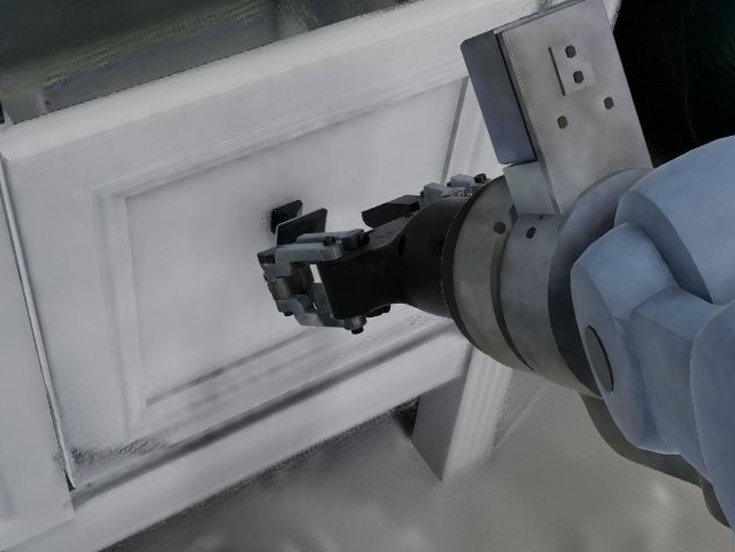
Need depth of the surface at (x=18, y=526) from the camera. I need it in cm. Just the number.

64.0

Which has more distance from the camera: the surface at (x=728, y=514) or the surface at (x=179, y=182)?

surface at (x=179, y=182)

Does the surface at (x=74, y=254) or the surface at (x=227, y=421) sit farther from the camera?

surface at (x=227, y=421)

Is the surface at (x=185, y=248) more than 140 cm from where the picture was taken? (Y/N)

N

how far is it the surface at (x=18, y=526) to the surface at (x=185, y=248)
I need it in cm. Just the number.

20.8

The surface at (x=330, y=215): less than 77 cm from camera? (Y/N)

Y

